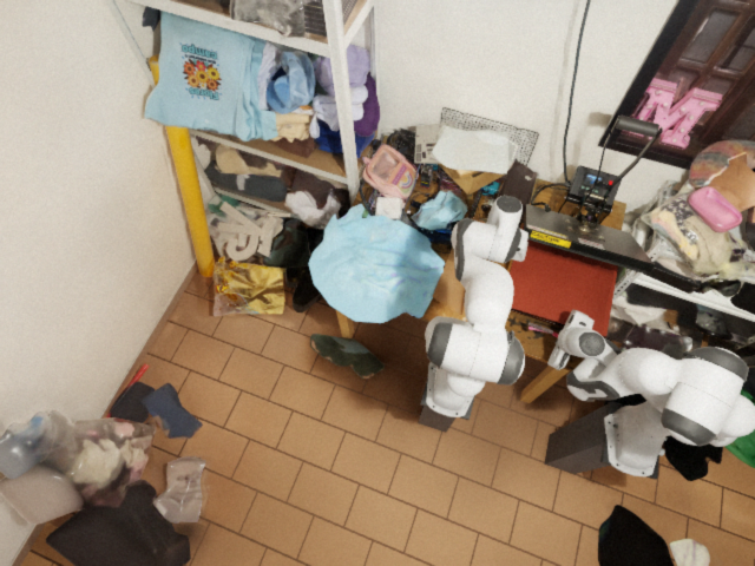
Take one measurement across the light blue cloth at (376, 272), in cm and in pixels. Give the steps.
Actual span: about 34.4 cm
Opposite edges: (346, 260), (430, 294)
Span in pixels = sqrt((430 - 346)^2 + (294 - 260)^2) = 91 px
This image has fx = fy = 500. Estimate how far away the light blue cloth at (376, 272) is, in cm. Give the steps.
Depth = focal length * actual span / span in pixels = 500 * 34.4 / 91 = 189.0 cm
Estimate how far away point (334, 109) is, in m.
1.87
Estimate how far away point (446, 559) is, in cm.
215.1
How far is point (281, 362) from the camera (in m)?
2.54
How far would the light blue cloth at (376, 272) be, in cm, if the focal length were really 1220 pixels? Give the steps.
Depth = focal length * actual span / span in pixels = 1220 * 34.4 / 91 = 461.2 cm
